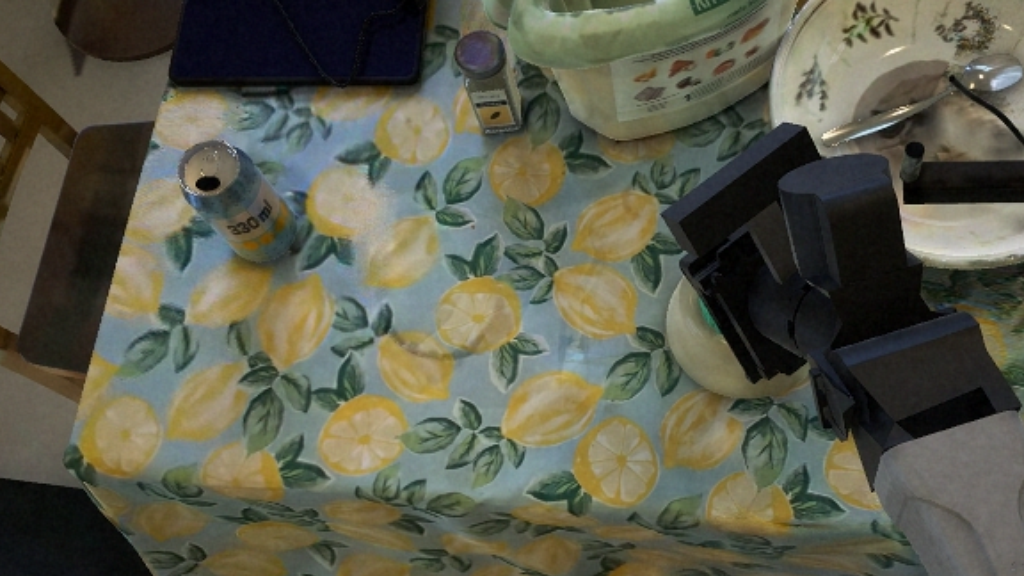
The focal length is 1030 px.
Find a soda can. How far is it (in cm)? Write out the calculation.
Location: (216, 169)
Edges: (189, 149), (286, 249)
Size in the image = √((286 - 189)² + (249 - 149)²) = 139 px
True size ≈ 12.5 cm
Distance = focal length × true size / size in the image = 1030 × 12.5 / 139 = 92.6 cm
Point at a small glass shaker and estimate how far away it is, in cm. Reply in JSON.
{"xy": [498, 105], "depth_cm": 97.2}
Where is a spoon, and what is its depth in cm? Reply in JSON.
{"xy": [994, 68], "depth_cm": 97.2}
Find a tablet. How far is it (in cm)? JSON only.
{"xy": [237, 50], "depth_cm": 105.7}
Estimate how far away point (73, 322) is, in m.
1.319
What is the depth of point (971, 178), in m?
0.685
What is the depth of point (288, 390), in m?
0.944
